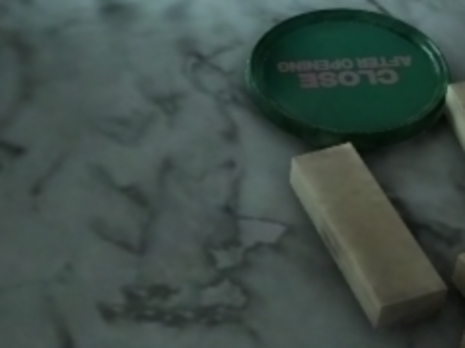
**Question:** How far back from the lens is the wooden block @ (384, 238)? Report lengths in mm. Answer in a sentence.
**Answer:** Looking through the camera, the wooden block @ (384, 238) is about 339 millimeters away.

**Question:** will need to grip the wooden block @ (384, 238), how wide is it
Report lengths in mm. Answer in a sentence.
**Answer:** The wooden block @ (384, 238) measures 28 millimeters across.

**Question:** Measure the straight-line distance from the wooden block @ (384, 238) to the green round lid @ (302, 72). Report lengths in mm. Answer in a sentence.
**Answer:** The direct distance between the wooden block @ (384, 238) and the green round lid @ (302, 72) works out to 106 millimeters.

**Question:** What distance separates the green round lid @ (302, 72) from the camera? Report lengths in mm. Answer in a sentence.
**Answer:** In this image, the depth of the green round lid @ (302, 72) is roughly 421 millimeters.

